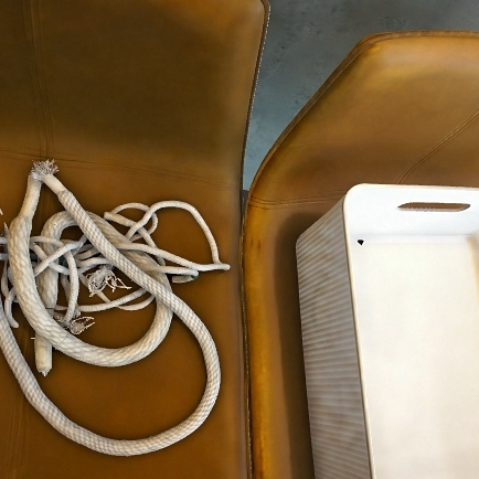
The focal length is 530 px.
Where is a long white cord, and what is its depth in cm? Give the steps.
Location: (192, 274)
Edges: (159, 202), (174, 282)
Apparent size = √((174 − 159)² + (282 − 202)²) = 81 px
True size ≈ 9.0 cm
Depth = focal length × true size / apparent size = 530 × 9.0 / 81 = 58.9 cm
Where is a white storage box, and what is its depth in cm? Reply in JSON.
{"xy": [445, 322], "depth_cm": 71.4}
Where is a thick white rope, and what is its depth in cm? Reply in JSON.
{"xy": [32, 304], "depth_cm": 51.7}
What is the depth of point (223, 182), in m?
0.609
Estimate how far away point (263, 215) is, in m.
0.624
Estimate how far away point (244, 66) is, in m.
0.469
